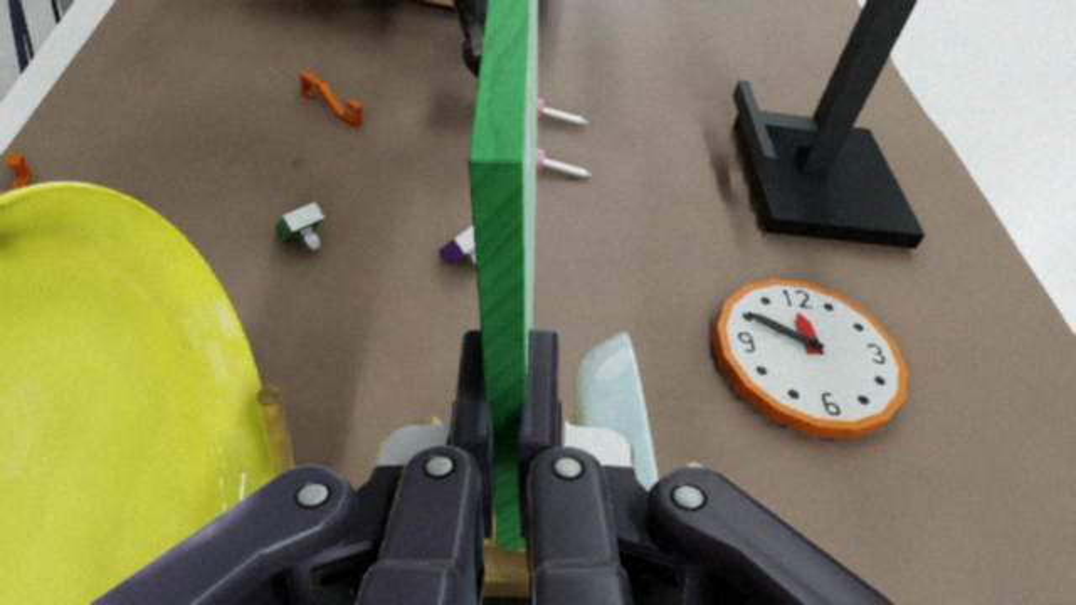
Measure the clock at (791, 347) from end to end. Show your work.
True span: about 12.7 cm
Opposite edges: (724, 303), (892, 414)
Apparent span = sqrt((892 - 724)^2 + (414 - 303)^2) = 201 px
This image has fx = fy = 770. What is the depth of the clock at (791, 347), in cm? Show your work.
Distance from the camera = focal length * true span / apparent span = 770 * 12.7 / 201 = 48.7 cm
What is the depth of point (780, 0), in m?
0.933
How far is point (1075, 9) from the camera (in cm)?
105.7
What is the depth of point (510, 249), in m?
0.109
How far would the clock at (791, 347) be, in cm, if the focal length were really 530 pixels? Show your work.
Distance from the camera = focal length * true span / apparent span = 530 * 12.7 / 201 = 33.5 cm
